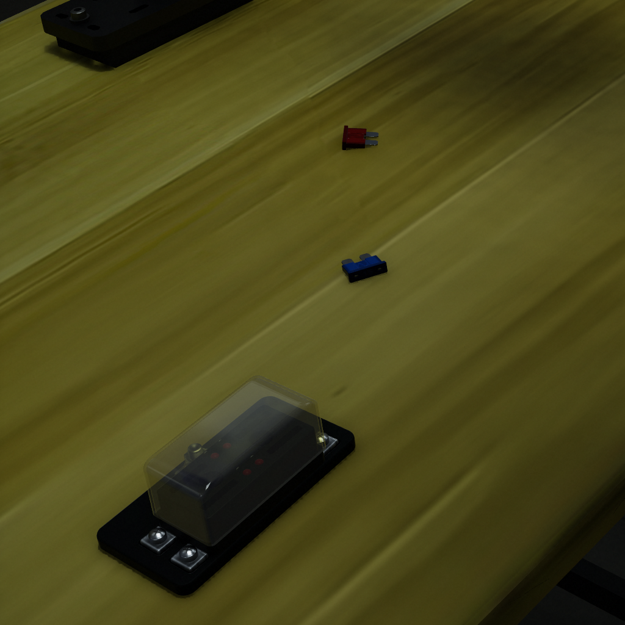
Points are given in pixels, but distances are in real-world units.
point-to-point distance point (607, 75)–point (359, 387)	30 cm.
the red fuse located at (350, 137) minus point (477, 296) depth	13 cm.
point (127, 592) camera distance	51 cm.
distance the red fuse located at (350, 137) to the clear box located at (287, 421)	28 cm.
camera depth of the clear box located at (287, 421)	53 cm.
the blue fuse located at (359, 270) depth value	66 cm.
